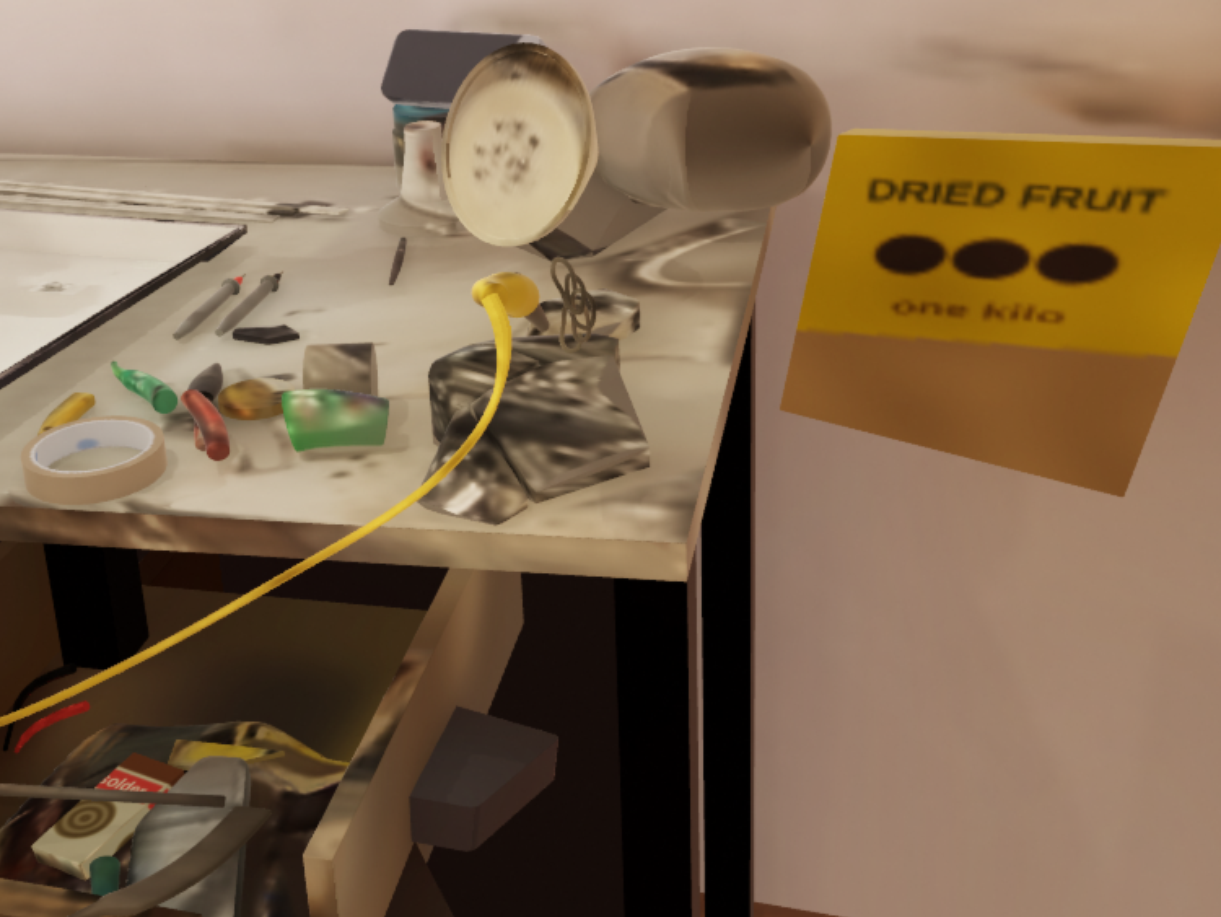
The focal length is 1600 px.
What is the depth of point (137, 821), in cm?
95.6
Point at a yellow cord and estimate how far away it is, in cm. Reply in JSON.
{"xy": [495, 318], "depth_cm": 81.3}
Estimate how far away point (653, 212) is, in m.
1.42
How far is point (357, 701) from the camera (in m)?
1.13
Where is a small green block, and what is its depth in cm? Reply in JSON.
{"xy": [305, 419], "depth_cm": 99.0}
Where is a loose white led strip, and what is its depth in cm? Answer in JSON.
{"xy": [59, 188], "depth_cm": 161.8}
